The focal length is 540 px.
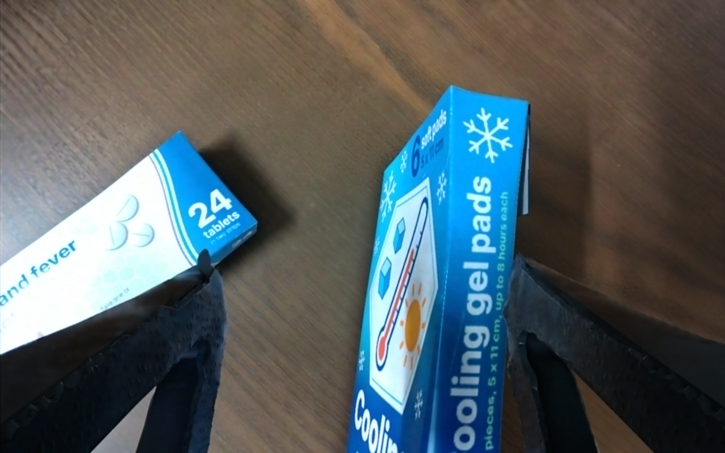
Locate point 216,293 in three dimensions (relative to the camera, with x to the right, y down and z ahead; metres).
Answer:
(-0.025, 0.012, 0.092)

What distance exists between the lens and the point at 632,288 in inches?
10.14

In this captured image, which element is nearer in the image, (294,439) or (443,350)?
(443,350)

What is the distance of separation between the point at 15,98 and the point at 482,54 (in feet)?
0.739

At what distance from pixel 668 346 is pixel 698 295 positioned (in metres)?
0.244

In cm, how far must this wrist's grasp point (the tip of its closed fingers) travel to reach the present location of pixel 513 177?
7.1

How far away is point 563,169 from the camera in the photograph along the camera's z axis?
0.264 m

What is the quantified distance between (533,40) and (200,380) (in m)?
0.249

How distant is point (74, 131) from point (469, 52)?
194mm

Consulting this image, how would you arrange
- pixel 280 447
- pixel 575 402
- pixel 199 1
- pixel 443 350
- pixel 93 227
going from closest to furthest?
pixel 575 402
pixel 443 350
pixel 93 227
pixel 280 447
pixel 199 1

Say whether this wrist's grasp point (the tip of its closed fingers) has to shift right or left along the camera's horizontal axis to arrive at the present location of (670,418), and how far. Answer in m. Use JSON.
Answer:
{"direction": "right", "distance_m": 0.027}

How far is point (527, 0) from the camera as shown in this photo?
0.277 metres

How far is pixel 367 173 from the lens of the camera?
0.257 metres

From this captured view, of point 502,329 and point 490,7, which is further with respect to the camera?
point 490,7

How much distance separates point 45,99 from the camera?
252mm

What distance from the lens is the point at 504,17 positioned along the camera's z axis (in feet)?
0.901

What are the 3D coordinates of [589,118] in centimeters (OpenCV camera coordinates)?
(11.4, -5.4, 26.9)

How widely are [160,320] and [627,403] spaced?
0.055m

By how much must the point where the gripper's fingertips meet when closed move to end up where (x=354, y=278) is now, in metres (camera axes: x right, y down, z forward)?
(-0.005, 0.012, 0.147)

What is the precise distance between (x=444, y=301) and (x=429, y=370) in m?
0.019

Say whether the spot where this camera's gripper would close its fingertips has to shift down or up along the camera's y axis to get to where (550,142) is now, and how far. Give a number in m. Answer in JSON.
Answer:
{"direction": "up", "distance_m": 0.054}

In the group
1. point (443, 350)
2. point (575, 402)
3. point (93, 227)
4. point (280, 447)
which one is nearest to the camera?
point (575, 402)

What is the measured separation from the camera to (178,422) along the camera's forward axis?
0.085 m

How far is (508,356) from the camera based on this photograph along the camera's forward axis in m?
0.249

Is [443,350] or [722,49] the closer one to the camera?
[443,350]

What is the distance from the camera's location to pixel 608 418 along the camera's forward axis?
0.247m

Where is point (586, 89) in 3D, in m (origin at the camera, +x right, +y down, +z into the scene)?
(0.113, -0.070, 0.272)
